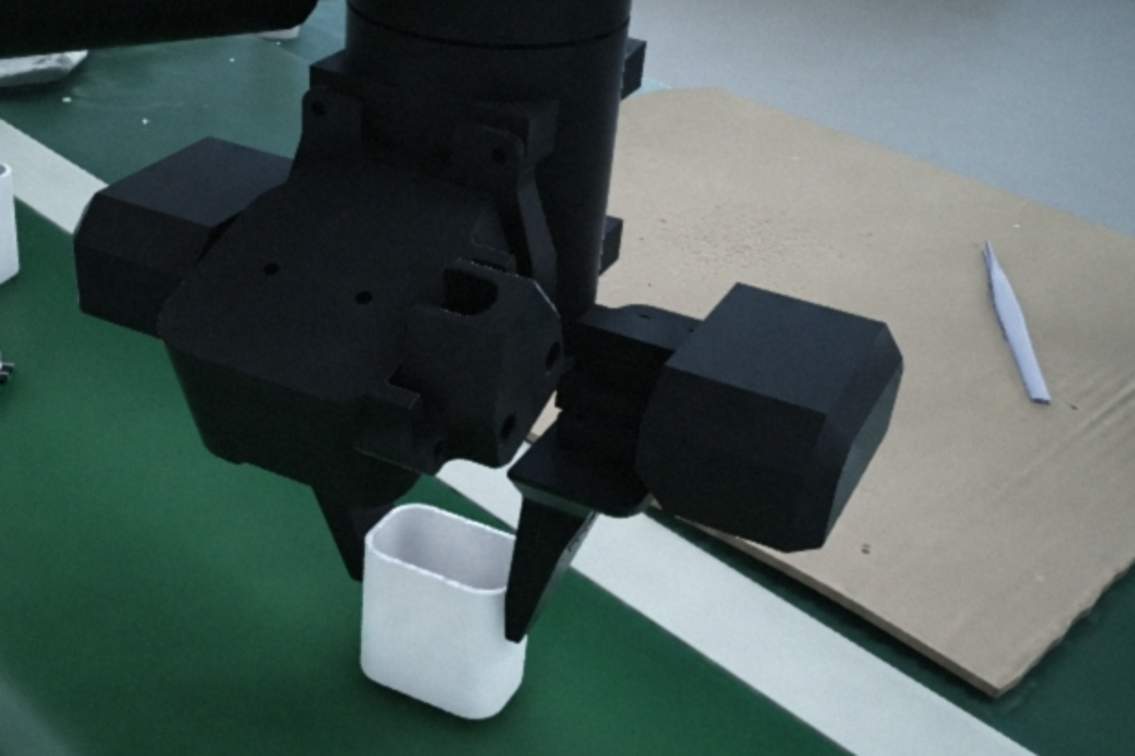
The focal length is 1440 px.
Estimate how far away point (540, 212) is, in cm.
27.9
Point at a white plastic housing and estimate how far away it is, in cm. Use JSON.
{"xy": [450, 574], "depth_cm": 39.2}
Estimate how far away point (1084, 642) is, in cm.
43.5
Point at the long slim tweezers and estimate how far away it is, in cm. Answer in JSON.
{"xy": [1010, 307], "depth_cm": 61.2}
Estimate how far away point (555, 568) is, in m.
0.34
